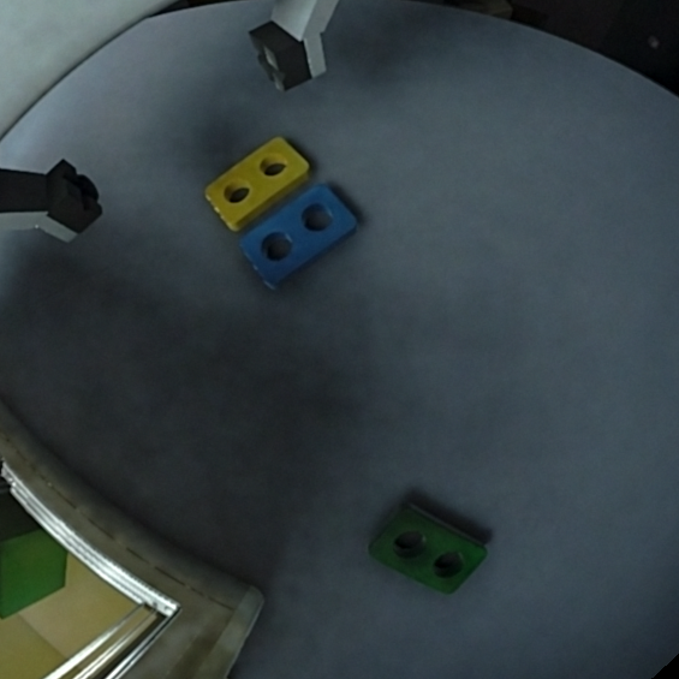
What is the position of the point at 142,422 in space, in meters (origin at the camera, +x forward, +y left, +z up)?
(0.136, 0.088, -0.040)

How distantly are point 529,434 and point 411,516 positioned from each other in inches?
2.28

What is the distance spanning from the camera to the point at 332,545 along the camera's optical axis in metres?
0.126

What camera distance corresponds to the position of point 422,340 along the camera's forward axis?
0.435 ft

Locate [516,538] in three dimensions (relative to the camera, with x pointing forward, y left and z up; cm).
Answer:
(12.0, -7.7, -8.9)

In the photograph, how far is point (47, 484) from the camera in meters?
0.112

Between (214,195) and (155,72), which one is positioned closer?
(214,195)

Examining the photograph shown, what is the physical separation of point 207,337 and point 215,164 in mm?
87

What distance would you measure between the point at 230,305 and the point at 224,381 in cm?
3.2

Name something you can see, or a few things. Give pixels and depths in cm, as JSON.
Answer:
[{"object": "green block", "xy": [446, 535], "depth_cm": 11.5}, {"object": "yellow block", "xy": [216, 191], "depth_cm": 13.7}, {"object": "blue block", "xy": [311, 246], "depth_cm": 13.1}]

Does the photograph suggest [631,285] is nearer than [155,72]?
Yes

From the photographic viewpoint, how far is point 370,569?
12.3 cm

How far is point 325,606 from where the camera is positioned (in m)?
0.122

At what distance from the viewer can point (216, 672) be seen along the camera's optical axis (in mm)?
69

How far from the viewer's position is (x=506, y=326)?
131 millimetres

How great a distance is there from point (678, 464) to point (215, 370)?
24.4 cm

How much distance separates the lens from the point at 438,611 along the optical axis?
4.67 inches
